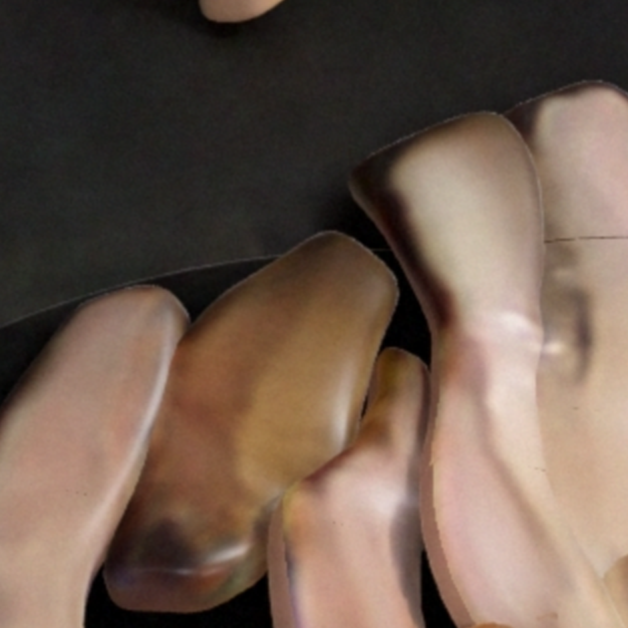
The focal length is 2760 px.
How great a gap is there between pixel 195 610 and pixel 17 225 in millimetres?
98

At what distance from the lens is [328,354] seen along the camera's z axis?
0.48 m

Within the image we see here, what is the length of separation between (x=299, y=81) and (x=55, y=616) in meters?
0.15

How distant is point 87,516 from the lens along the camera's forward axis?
1.512ft

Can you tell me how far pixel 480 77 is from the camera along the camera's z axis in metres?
0.56

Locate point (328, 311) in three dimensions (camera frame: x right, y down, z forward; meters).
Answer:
(0.002, 0.000, 0.488)

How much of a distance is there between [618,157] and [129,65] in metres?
0.10

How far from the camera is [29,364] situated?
0.50m

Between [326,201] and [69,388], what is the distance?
77 mm

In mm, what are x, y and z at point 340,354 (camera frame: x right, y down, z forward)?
(5, 7, 482)

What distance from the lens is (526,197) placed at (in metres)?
0.51

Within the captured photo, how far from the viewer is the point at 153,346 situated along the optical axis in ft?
1.59

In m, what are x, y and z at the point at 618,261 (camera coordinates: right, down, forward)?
(0.056, -0.010, 0.507)

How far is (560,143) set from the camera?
0.53 meters

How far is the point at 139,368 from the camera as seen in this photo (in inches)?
18.94

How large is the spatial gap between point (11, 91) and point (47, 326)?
6.3 centimetres

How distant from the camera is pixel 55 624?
44.3cm
